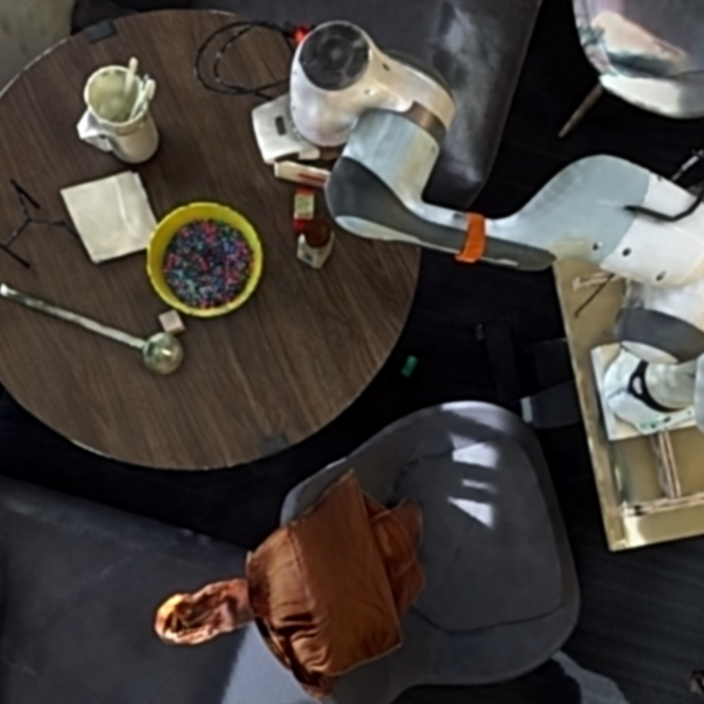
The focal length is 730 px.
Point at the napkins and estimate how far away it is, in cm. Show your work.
Pixel: (109, 232)
Edge pixels: (100, 179), (123, 254)
Apparent size = sqrt((123 - 100)^2 + (254 - 179)^2) = 78 px
Actual size: about 12.8 cm
Depth = focal length * actual size / apparent size = 730 * 12.8 / 78 = 119.8 cm
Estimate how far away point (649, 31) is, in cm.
196.3
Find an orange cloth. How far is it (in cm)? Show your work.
Pixel: (325, 620)
Edge pixels: (267, 539), (357, 665)
Apparent size = sqrt((357 - 267)^2 + (665 - 539)^2) = 155 px
Actual size: about 31.2 cm
Depth = focal length * actual size / apparent size = 730 * 31.2 / 155 = 146.9 cm
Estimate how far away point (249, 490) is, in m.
2.207
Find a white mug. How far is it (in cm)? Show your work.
Pixel: (145, 141)
Edge pixels: (80, 136), (157, 135)
Apparent size = sqrt((157 - 80)^2 + (136 - 135)^2) = 77 px
Actual size: about 12.0 cm
Depth = focal length * actual size / apparent size = 730 * 12.0 / 77 = 113.8 cm
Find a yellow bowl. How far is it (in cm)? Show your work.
Pixel: (159, 243)
Edge pixels: (147, 259), (262, 259)
Apparent size = 262 - 147 = 115 px
Actual size: about 17.6 cm
Depth = focal length * actual size / apparent size = 730 * 17.6 / 115 = 111.7 cm
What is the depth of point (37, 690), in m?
1.768
